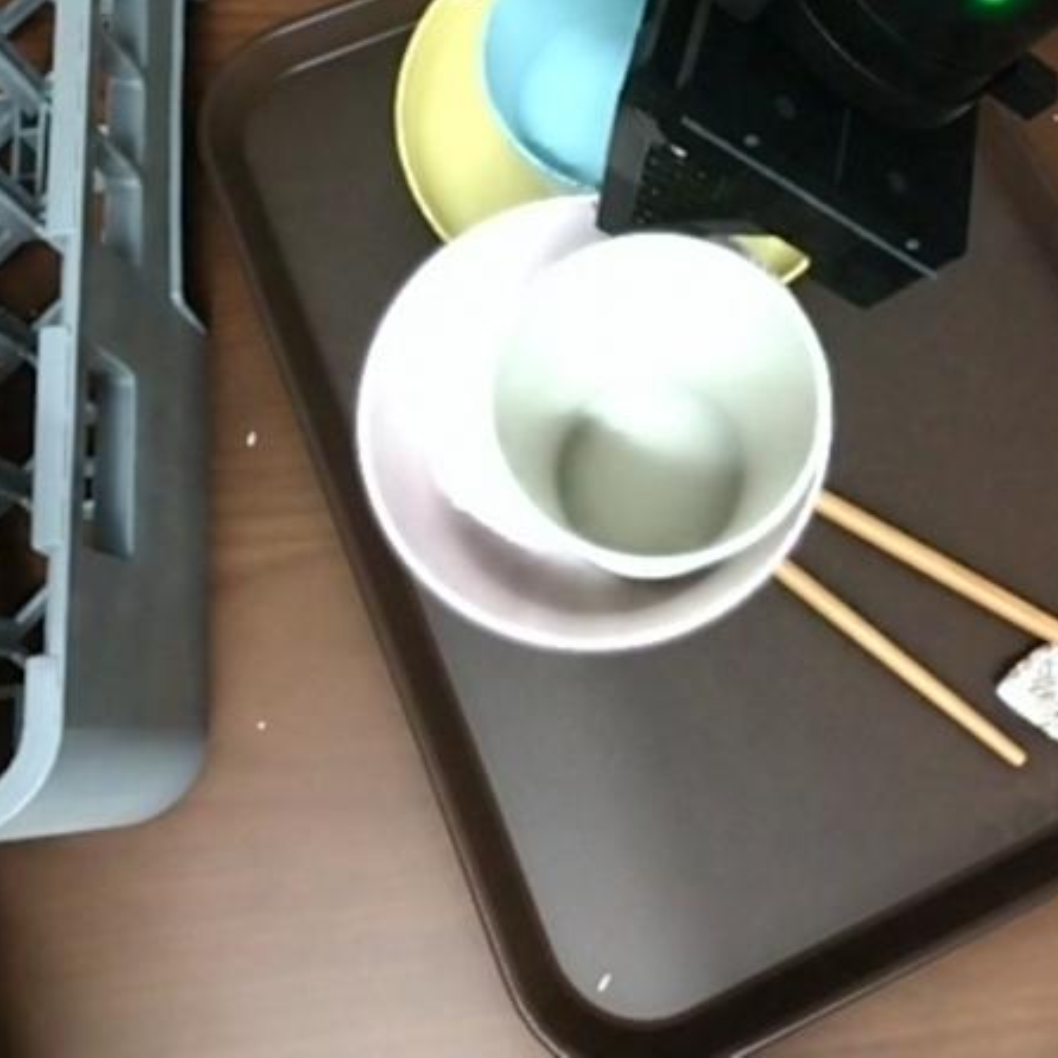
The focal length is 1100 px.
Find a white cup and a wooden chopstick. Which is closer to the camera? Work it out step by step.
White cup: at (672, 342), depth ≈ 29.4 cm
Wooden chopstick: at (931, 563), depth ≈ 38.8 cm
Comparison: 29.4 < 38.8
Closer: white cup
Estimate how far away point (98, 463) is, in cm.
34.3
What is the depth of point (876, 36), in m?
0.197
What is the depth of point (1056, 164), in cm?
45.2
